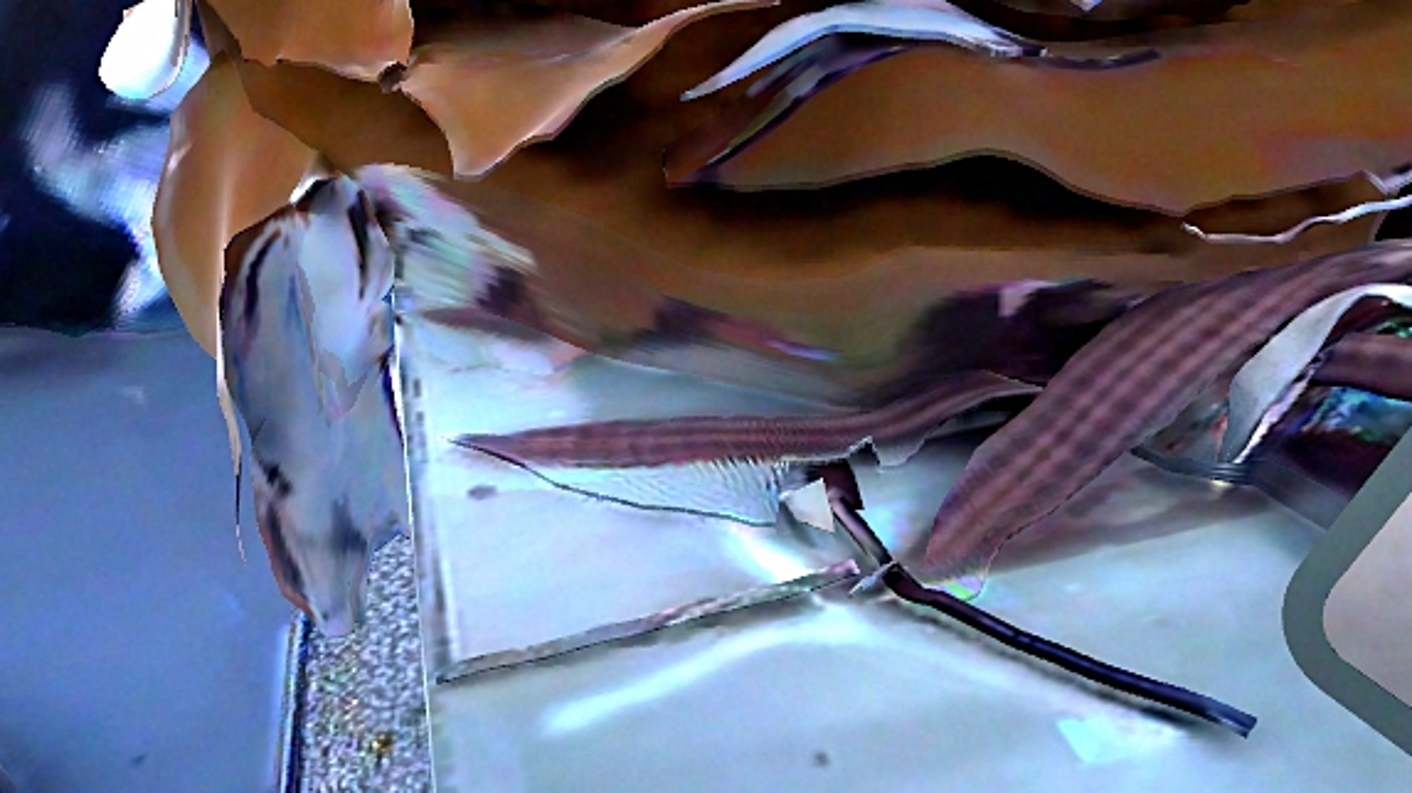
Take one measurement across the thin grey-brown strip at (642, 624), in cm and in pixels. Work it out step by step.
Physical span ≈ 14.1 cm
Opposite edges: (436, 678), (857, 568)
Apparent span = √((857 - 436)² + (678 - 568)²) = 435 px
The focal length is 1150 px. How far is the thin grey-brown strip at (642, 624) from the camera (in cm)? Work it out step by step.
Distance from the camera = focal length · physical span / apparent span = 1150 · 14.1 / 435 = 37.3 cm
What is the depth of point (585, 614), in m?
0.384
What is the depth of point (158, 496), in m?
1.817
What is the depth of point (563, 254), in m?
0.516
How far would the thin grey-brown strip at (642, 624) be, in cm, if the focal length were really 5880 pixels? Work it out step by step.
Distance from the camera = focal length · physical span / apparent span = 5880 · 14.1 / 435 = 190.6 cm
